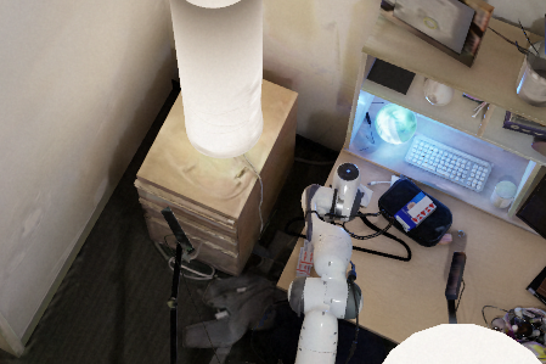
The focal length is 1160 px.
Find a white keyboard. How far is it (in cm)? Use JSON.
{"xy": [431, 155], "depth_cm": 408.4}
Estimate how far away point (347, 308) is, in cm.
335.7
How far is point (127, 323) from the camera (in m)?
4.698
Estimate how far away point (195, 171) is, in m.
4.202
